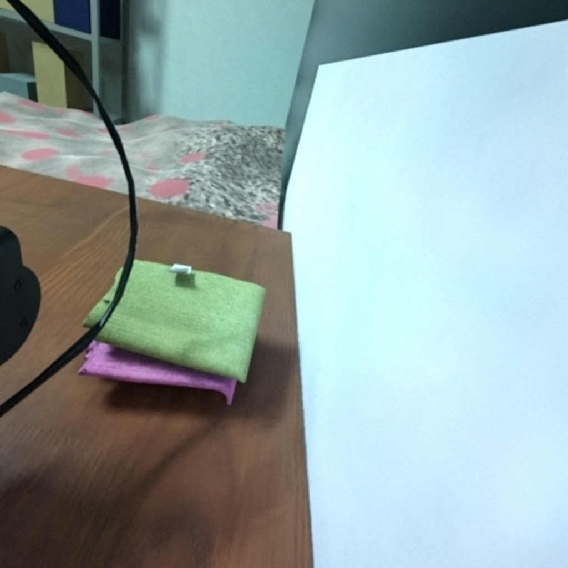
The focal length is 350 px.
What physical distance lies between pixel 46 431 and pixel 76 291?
0.203 metres

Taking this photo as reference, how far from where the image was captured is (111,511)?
0.839 ft

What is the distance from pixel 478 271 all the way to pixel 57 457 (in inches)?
12.87

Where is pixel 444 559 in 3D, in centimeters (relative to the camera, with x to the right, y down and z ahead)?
(6.2, 10.7, 13.5)

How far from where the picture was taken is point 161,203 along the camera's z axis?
2.436 feet

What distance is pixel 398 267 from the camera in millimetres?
226

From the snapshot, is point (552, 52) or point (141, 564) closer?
point (552, 52)

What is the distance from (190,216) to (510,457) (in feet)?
2.289

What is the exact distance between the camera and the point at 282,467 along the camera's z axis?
31.6 cm

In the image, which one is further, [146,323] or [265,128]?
[265,128]

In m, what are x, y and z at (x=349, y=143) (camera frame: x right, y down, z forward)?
(0.081, -0.172, 0.427)

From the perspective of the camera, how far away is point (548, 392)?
107 millimetres

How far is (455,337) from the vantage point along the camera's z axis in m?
0.156

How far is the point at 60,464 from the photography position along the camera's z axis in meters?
0.273

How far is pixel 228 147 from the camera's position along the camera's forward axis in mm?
1141

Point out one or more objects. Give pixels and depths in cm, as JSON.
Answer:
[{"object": "folded green cloth", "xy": [222, 329], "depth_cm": 34.2}]

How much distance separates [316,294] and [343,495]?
0.776 ft

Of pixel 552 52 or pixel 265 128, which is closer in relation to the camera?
pixel 552 52
